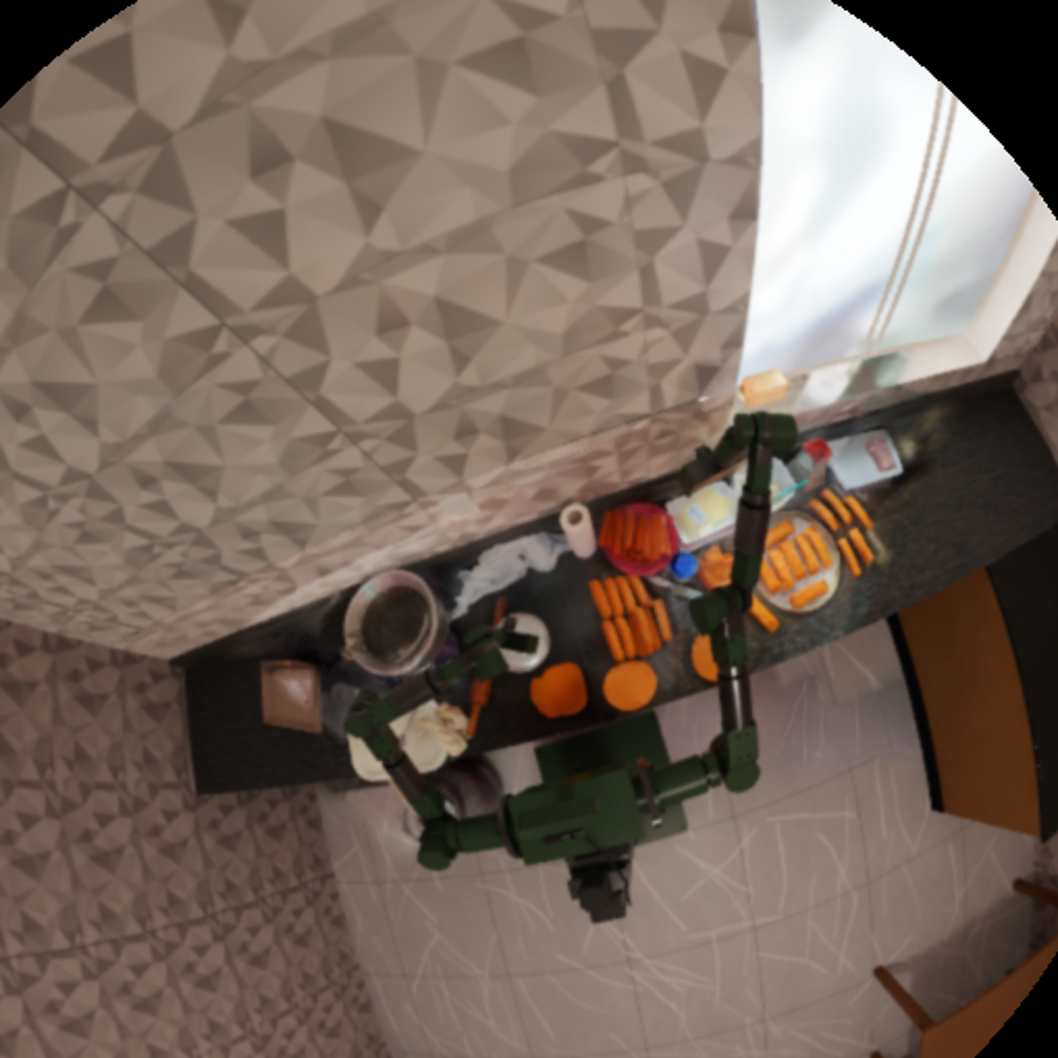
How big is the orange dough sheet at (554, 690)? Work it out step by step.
Actual size ≈ 15.7 cm
Opposite edges: (530, 694), (585, 686)
Apparent size = sqrt((585 - 530)^2 + (694 - 686)^2) = 56 px
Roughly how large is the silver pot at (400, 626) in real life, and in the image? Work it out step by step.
Actual size ≈ 30.9 cm
Opposite edges: (389, 675), (400, 569)
Apparent size = sqrt((400 - 389)^2 + (675 - 569)^2) = 107 px
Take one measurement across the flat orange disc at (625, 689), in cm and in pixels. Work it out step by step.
Actual size ≈ 14.1 cm
Opposite edges: (611, 704), (648, 667)
Apparent size = sqrt((648 - 611)^2 + (704 - 667)^2) = 52 px
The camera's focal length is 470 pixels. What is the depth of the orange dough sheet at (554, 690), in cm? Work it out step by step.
Depth = focal length * actual size / apparent size = 470 * 15.7 / 56 = 131.8 cm
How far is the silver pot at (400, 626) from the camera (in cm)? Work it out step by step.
Depth = focal length * actual size / apparent size = 470 * 30.9 / 107 = 135.7 cm
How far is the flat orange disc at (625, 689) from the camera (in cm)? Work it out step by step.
Depth = focal length * actual size / apparent size = 470 * 14.1 / 52 = 127.4 cm
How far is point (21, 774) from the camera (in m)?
0.904
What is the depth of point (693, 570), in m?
1.146
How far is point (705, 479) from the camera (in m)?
0.753
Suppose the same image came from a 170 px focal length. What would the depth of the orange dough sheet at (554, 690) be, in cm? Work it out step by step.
Depth = focal length * actual size / apparent size = 170 * 15.7 / 56 = 47.7 cm
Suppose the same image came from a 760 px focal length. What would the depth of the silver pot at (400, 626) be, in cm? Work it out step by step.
Depth = focal length * actual size / apparent size = 760 * 30.9 / 107 = 219.5 cm
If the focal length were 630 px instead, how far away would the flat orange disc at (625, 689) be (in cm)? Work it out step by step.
Depth = focal length * actual size / apparent size = 630 * 14.1 / 52 = 170.8 cm
